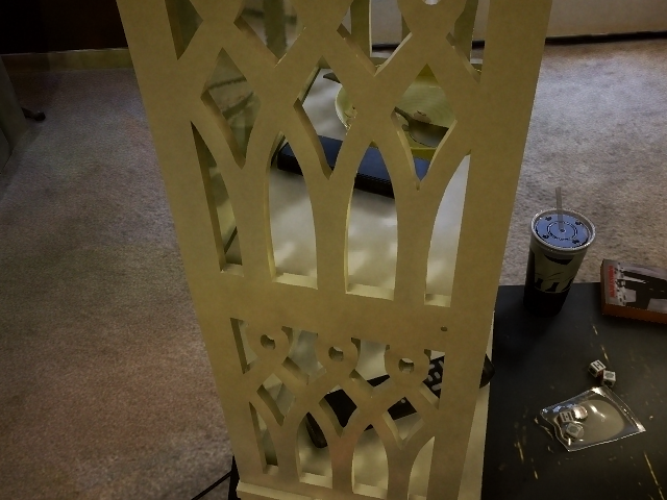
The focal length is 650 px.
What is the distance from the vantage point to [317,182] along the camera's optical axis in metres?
0.419

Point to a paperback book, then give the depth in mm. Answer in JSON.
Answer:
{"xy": [643, 284], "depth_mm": 1021}

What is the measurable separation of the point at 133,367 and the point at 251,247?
1088 millimetres

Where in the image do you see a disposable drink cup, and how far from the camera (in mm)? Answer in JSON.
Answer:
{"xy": [550, 285], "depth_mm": 954}

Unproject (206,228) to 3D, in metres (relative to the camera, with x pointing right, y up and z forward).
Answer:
(-0.091, 0.015, 0.472)

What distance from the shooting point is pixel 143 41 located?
380mm

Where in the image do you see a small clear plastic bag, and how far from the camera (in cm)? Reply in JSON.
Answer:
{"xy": [582, 431], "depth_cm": 83.9}

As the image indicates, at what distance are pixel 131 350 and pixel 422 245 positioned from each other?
1202 millimetres

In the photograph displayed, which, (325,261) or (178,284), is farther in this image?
(178,284)

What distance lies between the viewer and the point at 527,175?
1.931 m

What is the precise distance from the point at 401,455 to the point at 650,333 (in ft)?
1.818

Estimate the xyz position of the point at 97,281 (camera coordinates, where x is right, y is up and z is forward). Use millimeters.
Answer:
(-600, -81, 1661)

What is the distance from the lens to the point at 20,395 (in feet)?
4.626

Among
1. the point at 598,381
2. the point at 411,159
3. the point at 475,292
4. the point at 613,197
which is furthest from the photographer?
the point at 613,197

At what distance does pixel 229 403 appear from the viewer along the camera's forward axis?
624 mm

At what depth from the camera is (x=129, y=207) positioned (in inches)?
74.03

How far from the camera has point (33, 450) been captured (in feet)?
4.294

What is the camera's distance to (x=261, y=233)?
46.2 cm

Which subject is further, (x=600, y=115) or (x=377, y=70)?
(x=600, y=115)

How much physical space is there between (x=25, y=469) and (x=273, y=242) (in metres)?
1.008
